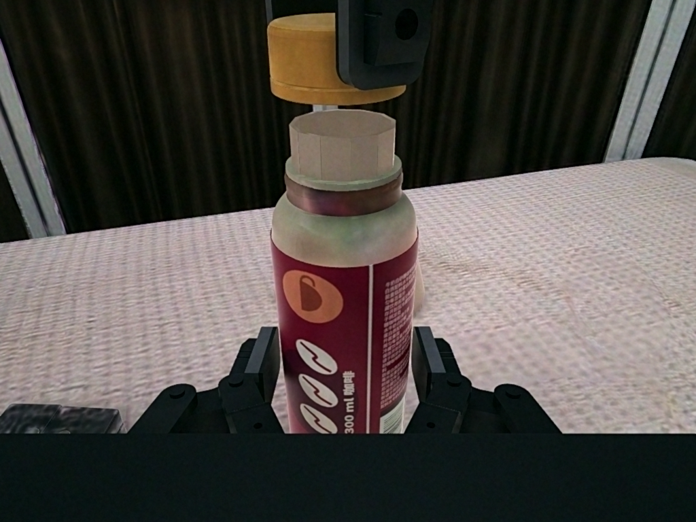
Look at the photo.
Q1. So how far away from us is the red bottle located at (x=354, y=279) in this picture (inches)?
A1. 6.0 in

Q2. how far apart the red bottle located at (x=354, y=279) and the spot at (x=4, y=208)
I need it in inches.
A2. 33.1 in

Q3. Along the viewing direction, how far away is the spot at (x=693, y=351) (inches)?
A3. 12.3 in

